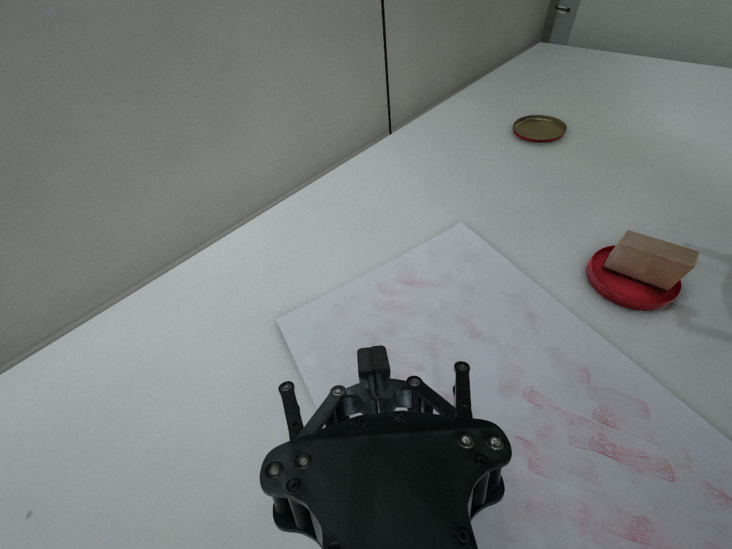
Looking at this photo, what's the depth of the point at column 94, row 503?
0.211 m

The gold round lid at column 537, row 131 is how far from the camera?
0.427 m

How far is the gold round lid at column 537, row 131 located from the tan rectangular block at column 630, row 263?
0.258 m

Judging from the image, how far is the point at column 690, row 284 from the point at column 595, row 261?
0.071 m

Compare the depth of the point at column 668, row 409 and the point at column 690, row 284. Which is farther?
the point at column 690, row 284

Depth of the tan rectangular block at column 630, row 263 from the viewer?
0.249 m

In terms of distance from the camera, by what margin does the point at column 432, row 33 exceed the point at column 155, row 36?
0.189 m

